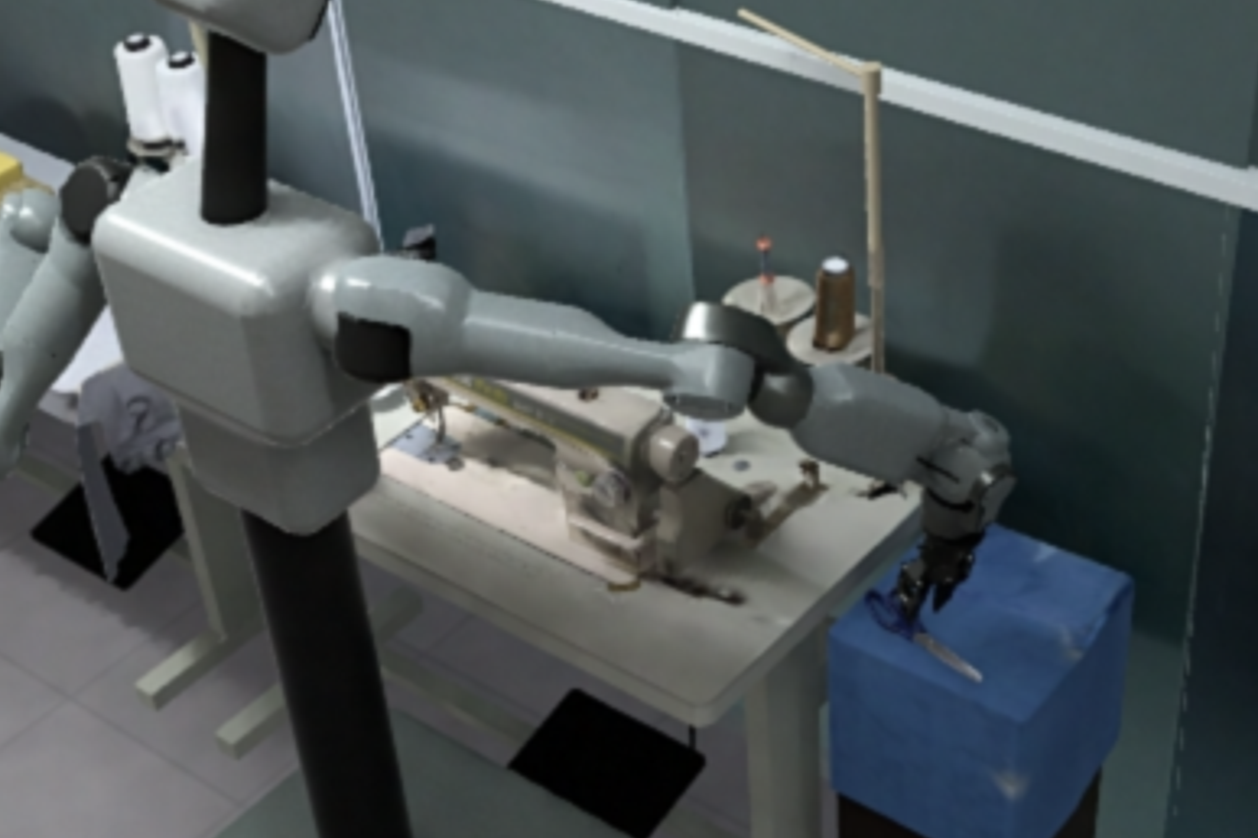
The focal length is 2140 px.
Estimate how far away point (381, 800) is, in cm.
285.0
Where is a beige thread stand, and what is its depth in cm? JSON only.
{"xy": [772, 297], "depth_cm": 287.4}
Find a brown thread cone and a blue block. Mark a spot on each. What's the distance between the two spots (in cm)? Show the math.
Brown thread cone: at (827, 323), depth ~ 275.5 cm
Blue block: at (921, 771), depth ~ 273.8 cm
Difference across the image ~ 58.8 cm
Depth difference = 275.5 - 273.8 = 1.7 cm
Distance = sqrt(difference across the image**2 + depth difference**2) = sqrt(58.8**2 + 1.7**2) = 58.8 cm
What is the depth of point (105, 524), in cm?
326.1
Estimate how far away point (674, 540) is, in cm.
271.6
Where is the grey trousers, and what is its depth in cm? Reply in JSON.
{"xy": [151, 427], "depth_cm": 307.4}
